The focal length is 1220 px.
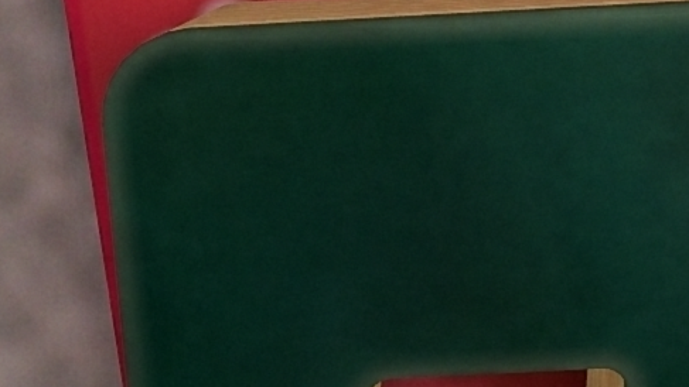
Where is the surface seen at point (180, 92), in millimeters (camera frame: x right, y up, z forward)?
(-15, 9, 112)

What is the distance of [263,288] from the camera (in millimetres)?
116

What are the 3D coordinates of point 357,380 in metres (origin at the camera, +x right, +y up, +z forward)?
(0.001, -0.018, 0.117)

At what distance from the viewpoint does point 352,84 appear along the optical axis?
4.34 inches

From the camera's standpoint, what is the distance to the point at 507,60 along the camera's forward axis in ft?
0.356

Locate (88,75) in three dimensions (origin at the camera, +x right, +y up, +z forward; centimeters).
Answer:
(-3.0, 1.4, 14.6)

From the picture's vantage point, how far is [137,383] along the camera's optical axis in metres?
0.119

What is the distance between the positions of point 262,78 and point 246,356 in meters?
0.027

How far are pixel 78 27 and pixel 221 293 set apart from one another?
4.4cm

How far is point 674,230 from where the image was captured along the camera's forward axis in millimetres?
111

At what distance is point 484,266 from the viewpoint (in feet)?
0.372

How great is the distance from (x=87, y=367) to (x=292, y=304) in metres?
0.063

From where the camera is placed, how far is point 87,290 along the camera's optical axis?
0.166 meters

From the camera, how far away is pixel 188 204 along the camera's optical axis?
0.114 meters

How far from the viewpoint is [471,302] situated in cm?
11.4
